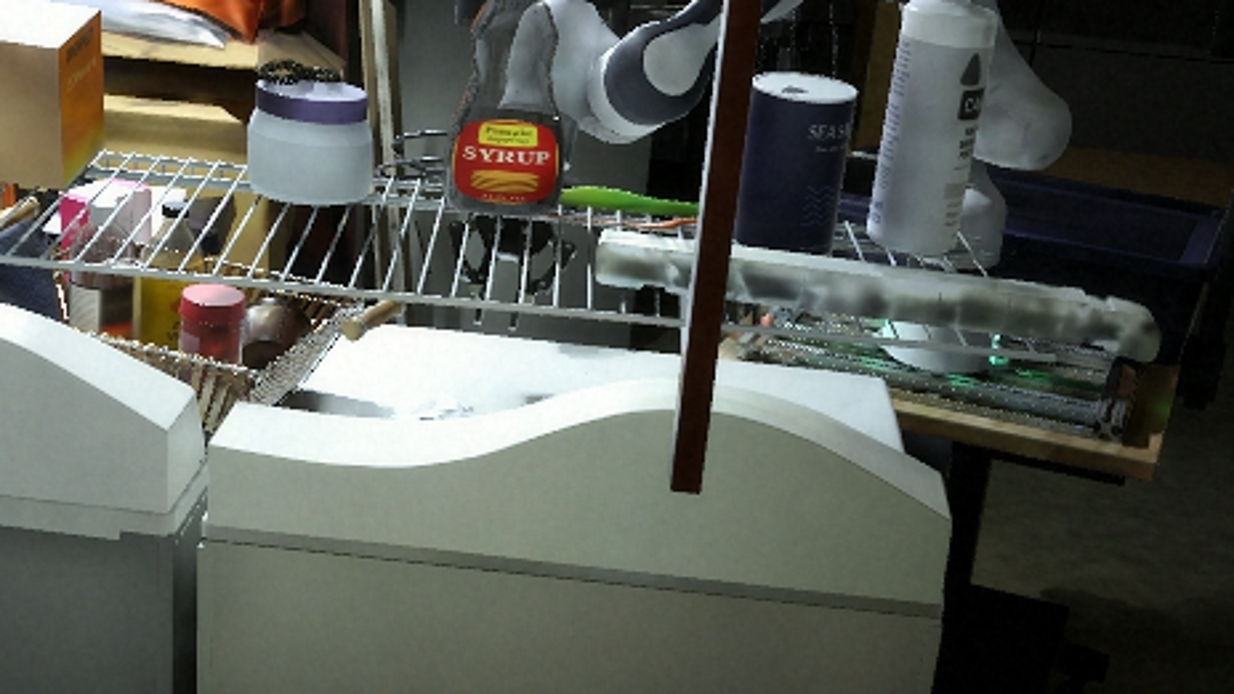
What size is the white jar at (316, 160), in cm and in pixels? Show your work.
True size: about 10.3 cm
Edge pixels: (247, 152), (372, 167)
Size in the image = sqrt((372 - 247)^2 + (167 - 152)^2) = 126 px
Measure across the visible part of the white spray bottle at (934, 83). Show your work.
True size: about 7.4 cm
Edge pixels: (893, 76), (983, 93)
Size in the image = sqrt((983 - 893)^2 + (93 - 76)^2) = 92 px
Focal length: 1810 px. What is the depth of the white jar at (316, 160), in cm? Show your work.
Distance = focal length * true size / size in the image = 1810 * 10.3 / 126 = 148.0 cm
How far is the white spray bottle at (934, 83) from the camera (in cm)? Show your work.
Distance = focal length * true size / size in the image = 1810 * 7.4 / 92 = 145.6 cm
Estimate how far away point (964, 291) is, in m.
1.35
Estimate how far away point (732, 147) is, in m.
1.25
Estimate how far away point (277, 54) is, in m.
3.53
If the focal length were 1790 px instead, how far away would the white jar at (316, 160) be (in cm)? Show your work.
Distance = focal length * true size / size in the image = 1790 * 10.3 / 126 = 146.3 cm
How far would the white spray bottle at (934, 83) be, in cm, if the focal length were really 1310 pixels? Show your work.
Distance = focal length * true size / size in the image = 1310 * 7.4 / 92 = 105.4 cm
